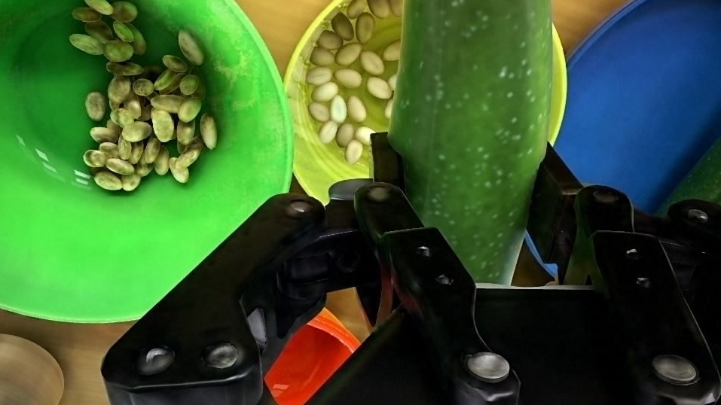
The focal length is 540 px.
[INFO] nearest to cam (the oval seed at pixel (x=97, y=103)|the spot at (x=279, y=129)): The spot at (x=279, y=129).
[INFO] distance the seeds at pixel (x=188, y=111) to the oval seed at pixel (x=97, y=103): 4 centimetres.
[INFO] the seeds at pixel (x=188, y=111) distance from viewpoint: 24 centimetres.
[INFO] sensor-to-spot at (x=46, y=137) distance: 25 centimetres.
[INFO] est. distance the spot at (x=279, y=129) to the spot at (x=46, y=137): 13 centimetres.
